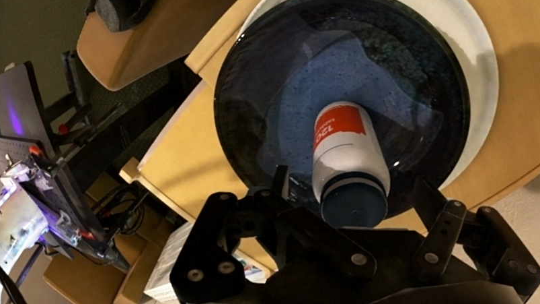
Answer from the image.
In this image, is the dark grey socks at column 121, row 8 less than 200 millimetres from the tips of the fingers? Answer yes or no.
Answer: No
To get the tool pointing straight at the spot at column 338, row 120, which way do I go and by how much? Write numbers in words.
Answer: Ten millimetres left, thirty-four millimetres up
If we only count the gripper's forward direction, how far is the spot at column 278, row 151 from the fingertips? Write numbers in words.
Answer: Fifty-four millimetres
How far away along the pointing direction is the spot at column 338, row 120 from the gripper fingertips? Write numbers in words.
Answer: Twenty millimetres
